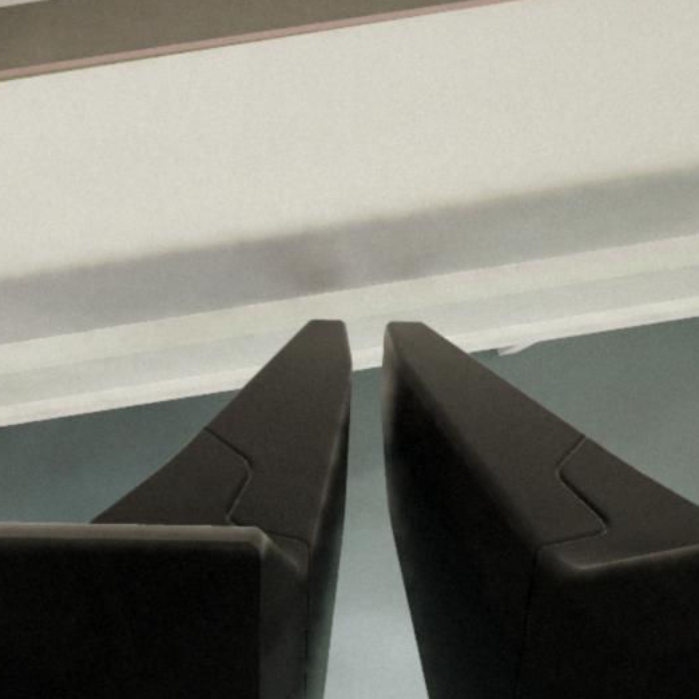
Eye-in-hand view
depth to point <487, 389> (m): 0.090
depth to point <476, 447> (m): 0.078
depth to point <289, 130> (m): 0.075
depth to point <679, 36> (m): 0.076
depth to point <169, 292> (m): 0.090
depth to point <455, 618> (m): 0.083
